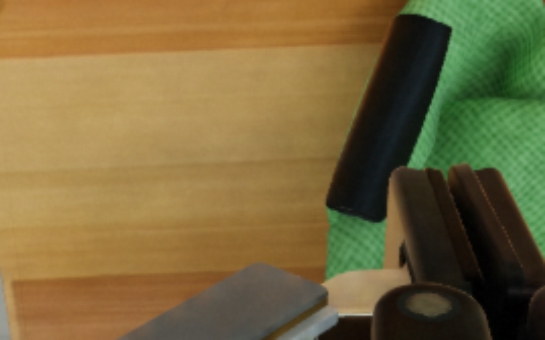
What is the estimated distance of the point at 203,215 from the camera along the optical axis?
30.3 centimetres

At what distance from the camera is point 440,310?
12.5 cm

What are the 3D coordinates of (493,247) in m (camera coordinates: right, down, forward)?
(0.026, 0.009, 0.143)

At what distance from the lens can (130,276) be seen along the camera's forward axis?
0.31 m

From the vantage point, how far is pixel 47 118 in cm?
29.1

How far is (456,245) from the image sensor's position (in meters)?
0.15

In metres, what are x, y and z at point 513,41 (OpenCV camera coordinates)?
(0.055, -0.029, 0.274)

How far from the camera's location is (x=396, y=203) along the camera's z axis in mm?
161

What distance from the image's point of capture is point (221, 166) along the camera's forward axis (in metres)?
0.30

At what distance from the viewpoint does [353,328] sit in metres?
0.13

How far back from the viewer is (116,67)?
28.6 cm

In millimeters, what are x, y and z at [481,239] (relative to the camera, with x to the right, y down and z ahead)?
(26, 9, 149)
